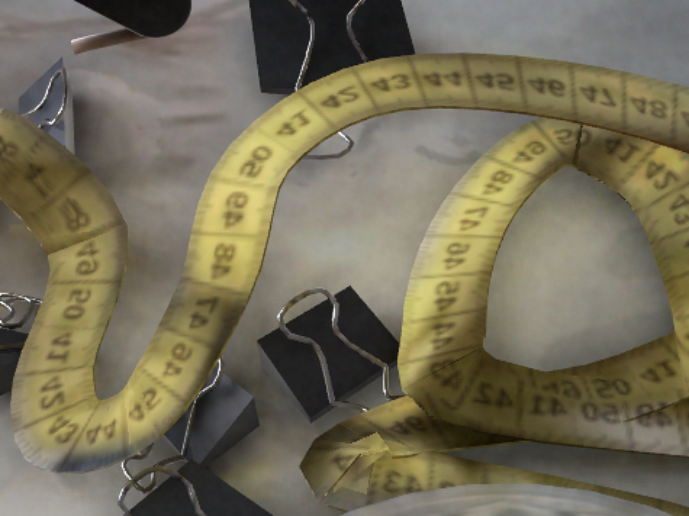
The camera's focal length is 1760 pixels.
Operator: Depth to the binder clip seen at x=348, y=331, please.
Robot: 0.344m
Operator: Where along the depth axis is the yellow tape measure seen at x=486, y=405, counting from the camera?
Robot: 0.322m
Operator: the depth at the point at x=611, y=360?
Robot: 0.338m
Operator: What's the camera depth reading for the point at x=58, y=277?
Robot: 0.346m
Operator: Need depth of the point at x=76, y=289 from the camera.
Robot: 0.343m
